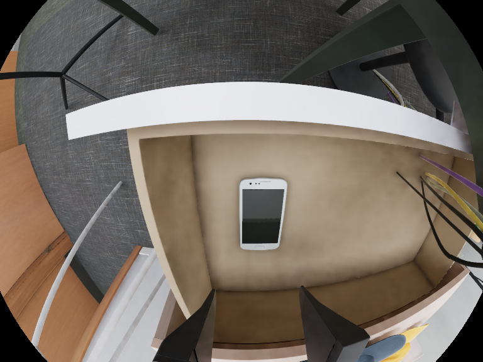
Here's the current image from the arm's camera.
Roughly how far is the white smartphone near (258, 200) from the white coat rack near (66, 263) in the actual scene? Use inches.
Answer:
23.1in.
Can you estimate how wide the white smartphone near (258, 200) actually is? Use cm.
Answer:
6.7cm.
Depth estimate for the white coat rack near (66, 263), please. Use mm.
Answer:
322mm.
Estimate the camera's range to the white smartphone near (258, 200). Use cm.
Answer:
25.5cm.
